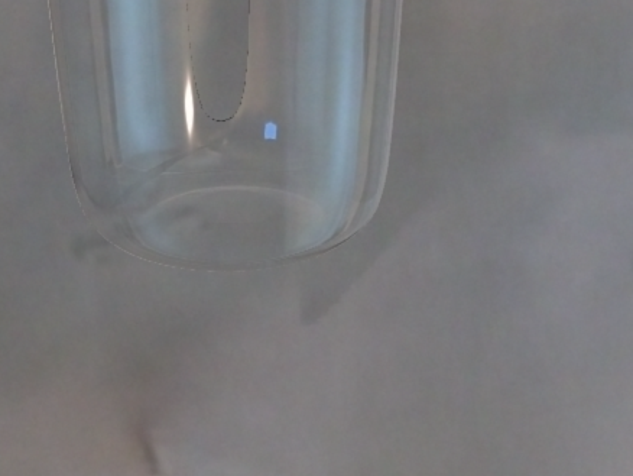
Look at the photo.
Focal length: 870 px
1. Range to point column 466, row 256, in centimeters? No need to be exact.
Point column 466, row 256 sits about 22cm away.
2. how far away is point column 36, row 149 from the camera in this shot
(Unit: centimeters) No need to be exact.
That's 19cm.
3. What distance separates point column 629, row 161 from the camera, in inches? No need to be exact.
Around 9in.
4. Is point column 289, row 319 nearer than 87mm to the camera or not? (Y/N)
N
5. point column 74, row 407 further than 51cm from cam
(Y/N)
N
